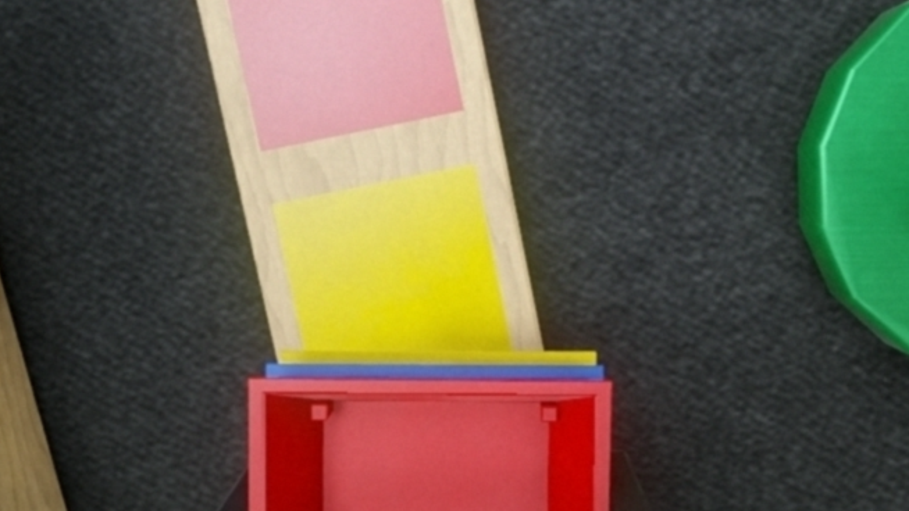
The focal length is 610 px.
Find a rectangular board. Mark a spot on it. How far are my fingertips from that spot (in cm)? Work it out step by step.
Where the fingertips would meet: at (440, 473), depth ≈ 11.9 cm
Rectangular board: at (382, 225), depth ≈ 15.9 cm
Ahead = object depth - fingertip depth = 15.9 - 11.9 = 4.0 cm
Right of the fingertips ≈ -1.8 cm
Down from the fingertips ≈ -4.6 cm
Straight-line distance = sqrt(ahead^2 + right^2 + down^2) = sqrt(4.0^2 + (-1.8)^2 + (-4.6)^2) = 6.4 cm
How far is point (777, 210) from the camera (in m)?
0.166
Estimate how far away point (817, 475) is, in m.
0.170
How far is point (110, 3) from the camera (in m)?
0.164
